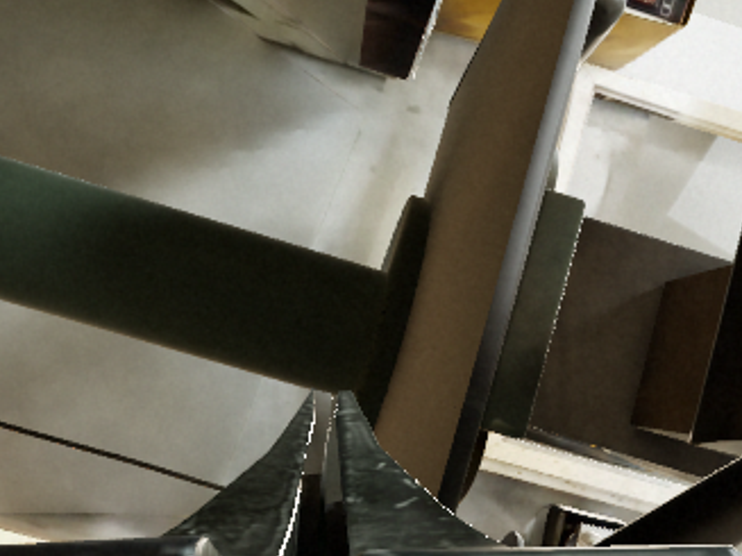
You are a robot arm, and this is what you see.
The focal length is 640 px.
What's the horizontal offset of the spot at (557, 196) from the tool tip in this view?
Right: 3.5 inches.
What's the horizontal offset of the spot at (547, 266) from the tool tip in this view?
Right: 3.3 inches.
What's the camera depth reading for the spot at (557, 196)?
Roughly 10.0 inches.
